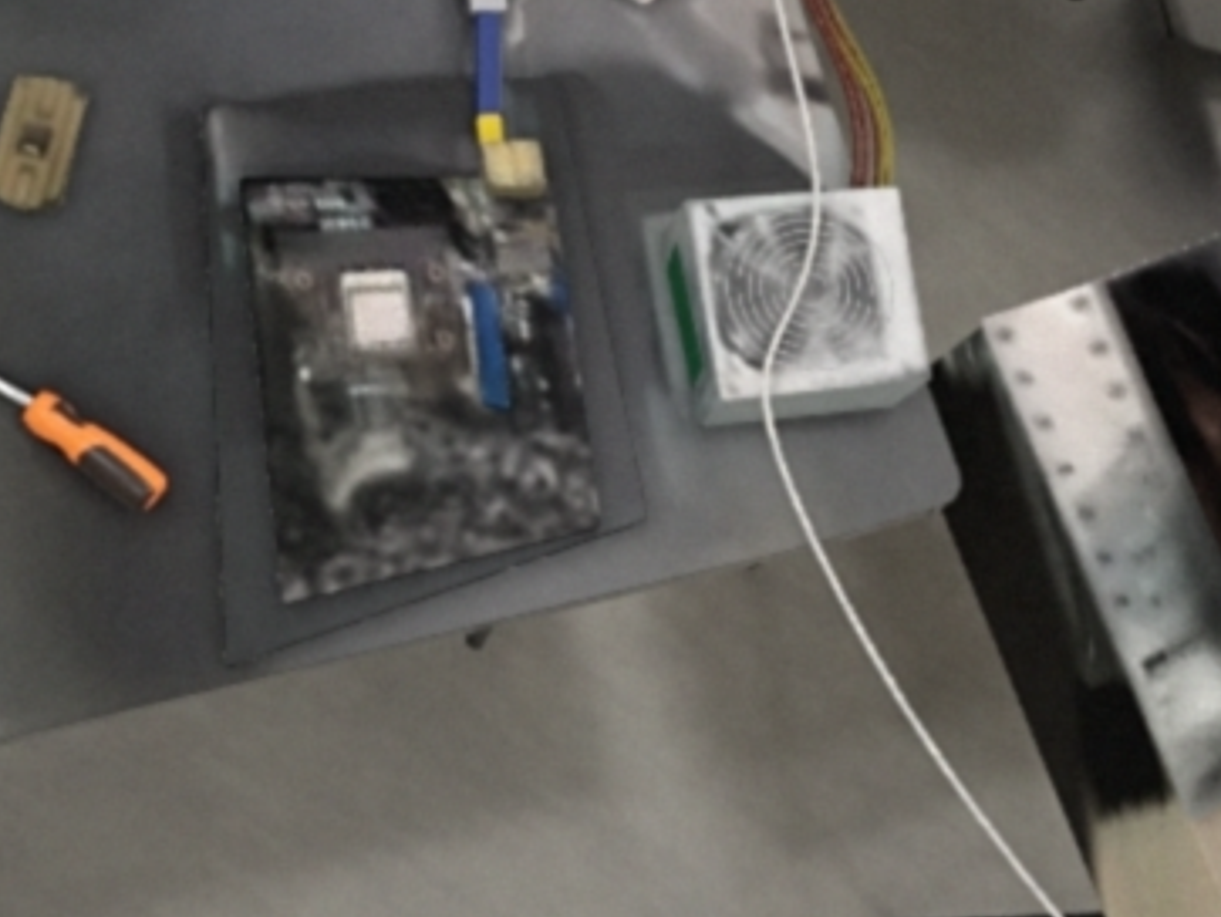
Prompt: How broad is the black motherboard at (440, 278)? Report lengths in metres. Digits only.
Response: 0.23

Prompt: What's the camera's distance to the grey power supply at (848, 352)? Report lengths in metres. Digits only.
Response: 1.47

Prompt: The black motherboard at (440, 278) from the flat black rectangular slab at (406, 150), distance? Report lengths in metres. Digits only.
Response: 0.10

